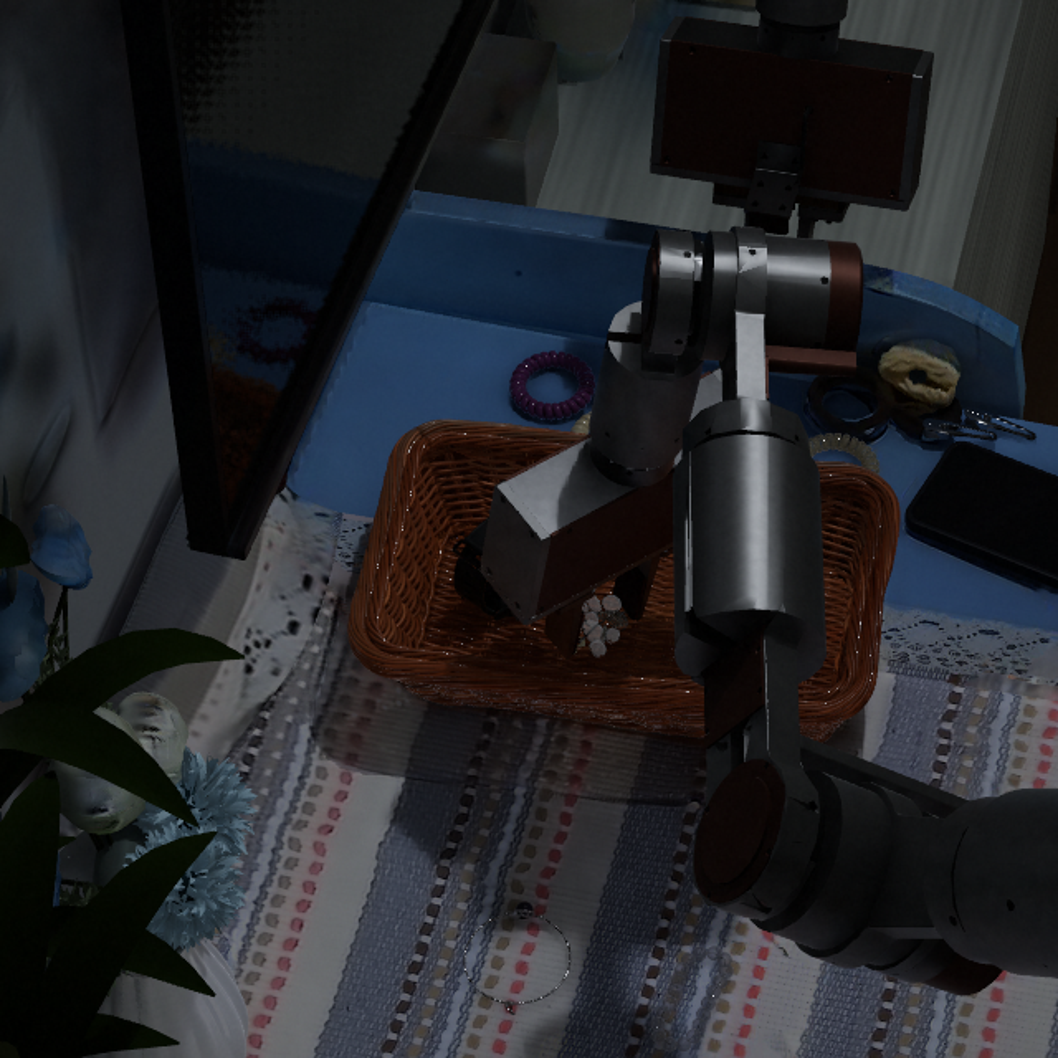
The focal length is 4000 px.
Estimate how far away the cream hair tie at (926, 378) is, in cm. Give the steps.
Physical size ~ 4.9 cm
Edge pixels: (878, 365), (955, 387)
Size in the image = sqrt((955 - 878)**2 + (387 - 365)**2) = 80 px
Depth = focal length * physical size / size in the image = 4000 * 4.9 / 80 = 245.0 cm
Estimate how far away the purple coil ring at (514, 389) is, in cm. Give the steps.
Physical size ~ 5.2 cm
Edge pixels: (509, 385), (594, 385)
Size in the image = 594 - 509 = 85 px
Depth = focal length * physical size / size in the image = 4000 * 5.2 / 85 = 244.7 cm
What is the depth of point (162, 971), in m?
1.711
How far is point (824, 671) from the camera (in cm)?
228.2
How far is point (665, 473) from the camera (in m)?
2.130
